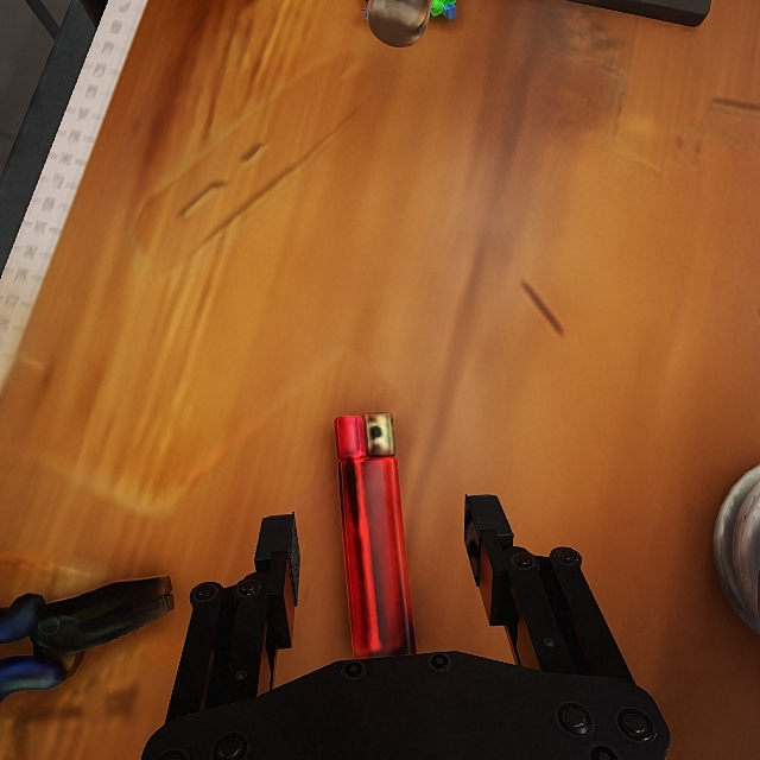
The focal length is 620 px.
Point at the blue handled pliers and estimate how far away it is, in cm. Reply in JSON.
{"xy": [106, 605], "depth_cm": 20.3}
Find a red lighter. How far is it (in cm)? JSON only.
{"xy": [366, 546], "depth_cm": 20.7}
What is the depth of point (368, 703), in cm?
11.2
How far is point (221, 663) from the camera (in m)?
0.144
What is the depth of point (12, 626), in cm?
19.6
